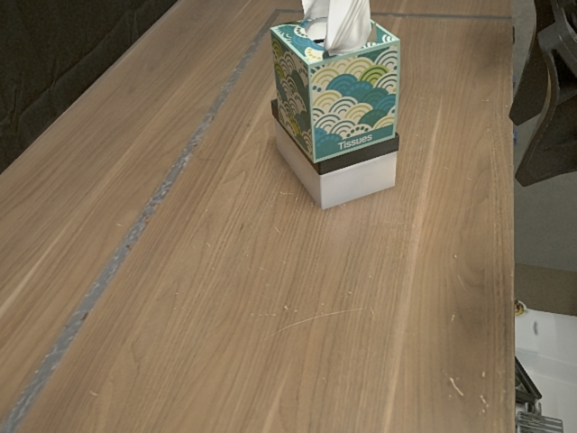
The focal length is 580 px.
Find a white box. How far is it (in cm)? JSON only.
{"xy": [339, 180], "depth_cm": 74.1}
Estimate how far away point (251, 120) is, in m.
0.94
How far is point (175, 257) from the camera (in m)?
0.72
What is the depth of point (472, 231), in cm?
71.1
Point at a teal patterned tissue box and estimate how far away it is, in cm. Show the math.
Position in the image: (318, 116)
Endpoints: (276, 94), (399, 82)
Size in pixels = √((399 - 276)² + (94 - 82)²) = 124 px
Actual size ≈ 15.6 cm
Depth = focal length · actual size / size in pixels = 580 · 15.6 / 124 = 73.0 cm
